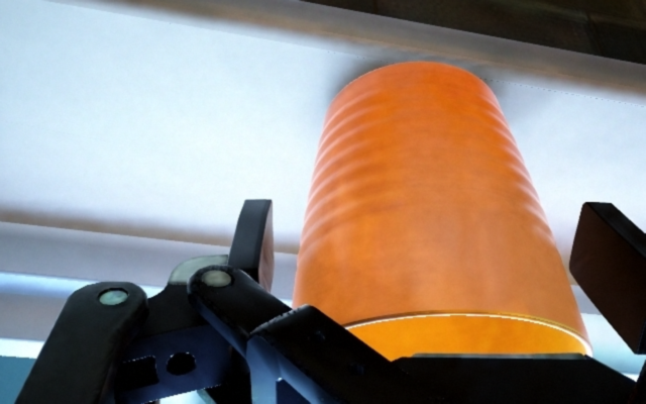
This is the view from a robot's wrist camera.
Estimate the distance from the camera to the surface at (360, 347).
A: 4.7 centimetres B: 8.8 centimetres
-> B
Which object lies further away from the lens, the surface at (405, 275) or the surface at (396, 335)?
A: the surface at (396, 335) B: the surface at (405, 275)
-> A
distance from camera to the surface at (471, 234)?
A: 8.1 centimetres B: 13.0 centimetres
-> B
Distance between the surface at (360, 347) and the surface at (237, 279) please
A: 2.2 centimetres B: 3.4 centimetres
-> B
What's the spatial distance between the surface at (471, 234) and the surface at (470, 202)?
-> 0.9 centimetres
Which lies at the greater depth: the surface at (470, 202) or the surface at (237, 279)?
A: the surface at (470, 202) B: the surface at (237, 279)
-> A
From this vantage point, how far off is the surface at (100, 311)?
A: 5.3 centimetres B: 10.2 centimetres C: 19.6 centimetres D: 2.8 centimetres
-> B
